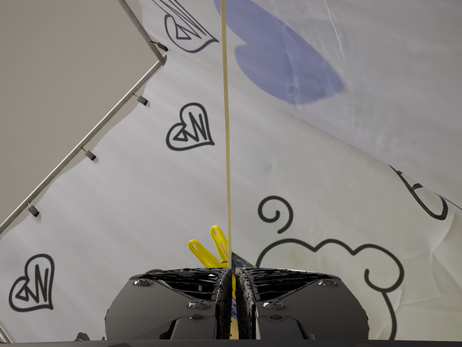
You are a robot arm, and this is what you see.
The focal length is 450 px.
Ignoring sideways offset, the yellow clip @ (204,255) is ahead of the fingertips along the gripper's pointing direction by 149 millimeters.
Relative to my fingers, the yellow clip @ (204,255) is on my left.
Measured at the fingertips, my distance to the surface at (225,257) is 165 millimeters.
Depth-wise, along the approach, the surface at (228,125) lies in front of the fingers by 75 millimeters.
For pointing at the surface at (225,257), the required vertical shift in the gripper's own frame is down.
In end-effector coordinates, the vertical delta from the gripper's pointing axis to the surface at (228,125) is 66 millimeters up.
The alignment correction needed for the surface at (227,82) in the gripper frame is 3 millimeters to the left and 87 millimeters up.
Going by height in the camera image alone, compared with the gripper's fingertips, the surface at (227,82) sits higher.
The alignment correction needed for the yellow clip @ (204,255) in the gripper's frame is 20 millimeters to the left and 19 millimeters down.
